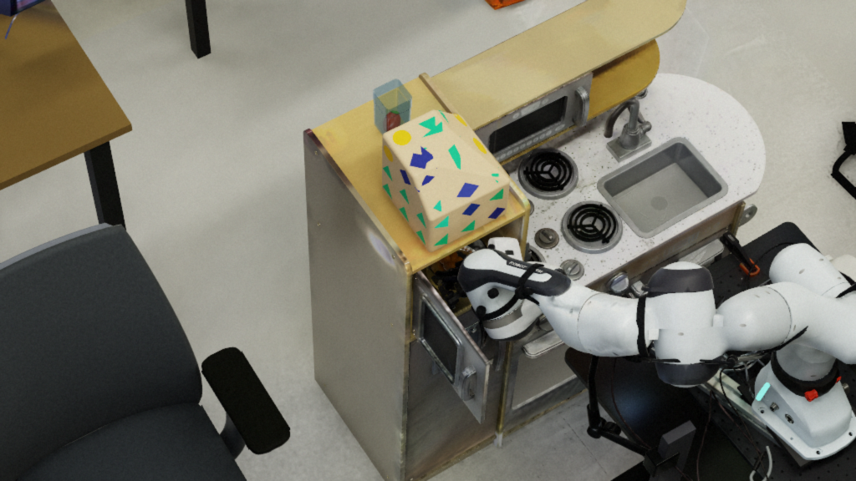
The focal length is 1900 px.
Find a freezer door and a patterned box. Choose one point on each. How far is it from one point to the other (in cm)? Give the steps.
Freezer door: pixel (433, 316), depth ≈ 362.0 cm
Patterned box: pixel (438, 208), depth ≈ 350.1 cm
Gap across the image ≈ 20.4 cm
Depth gap = 362.0 - 350.1 = 11.9 cm
Total distance = √(gap across the image² + depth gap²) = √(20.4² + 11.9²) = 23.6 cm
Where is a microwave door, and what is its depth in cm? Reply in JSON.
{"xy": [527, 126], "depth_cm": 392.0}
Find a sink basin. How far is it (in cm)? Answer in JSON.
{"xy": [685, 173], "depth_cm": 433.3}
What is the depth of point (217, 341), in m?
4.636
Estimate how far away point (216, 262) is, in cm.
475.9
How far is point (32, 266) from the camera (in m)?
3.588
